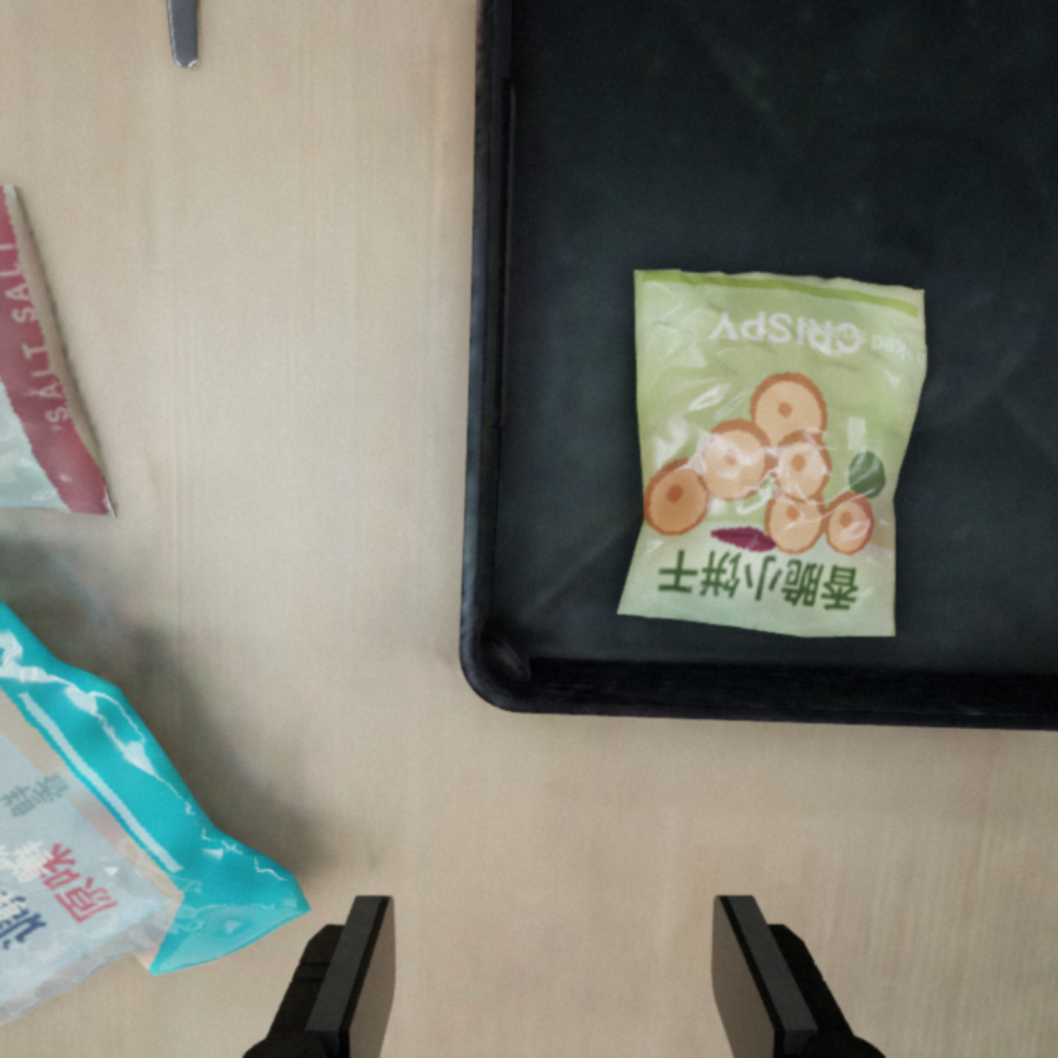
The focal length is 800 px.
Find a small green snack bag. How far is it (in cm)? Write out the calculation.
Pixel: (791, 467)
Edges: (765, 630), (782, 274)
Span in pixels = sqrt((782 - 765)^2 + (630 - 274)^2) = 356 px
Real span: about 11.2 cm
Distance = focal length * real span / span in pixels = 800 * 11.2 / 356 = 25.2 cm
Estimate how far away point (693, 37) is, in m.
0.251
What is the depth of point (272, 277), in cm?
26.7
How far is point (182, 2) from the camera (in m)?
0.252
